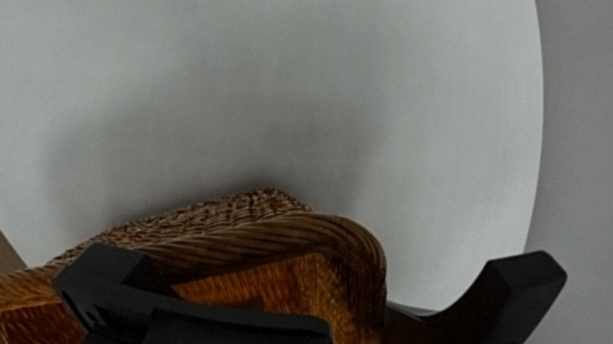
Input: Is the point at [112, 163] positioned less than 10 cm from the arm's fingertips?
[1] No
[2] Yes
Output: 1
Input: How far must the jaws travel forward to reach the level of the point at [546, 55]?
[1] 9.9 cm
[2] 20.2 cm
Output: 2
Input: Relative to the gripper, how far over to the left or right is the point at [546, 55]?
[1] 31.5 cm to the left
[2] 31.5 cm to the right
Output: 2
Input: Need the vertical delta between the gripper's pointing axis and the point at [546, 55] in gripper coordinates.
[1] 16.8 cm up
[2] 16.8 cm down
Output: 1
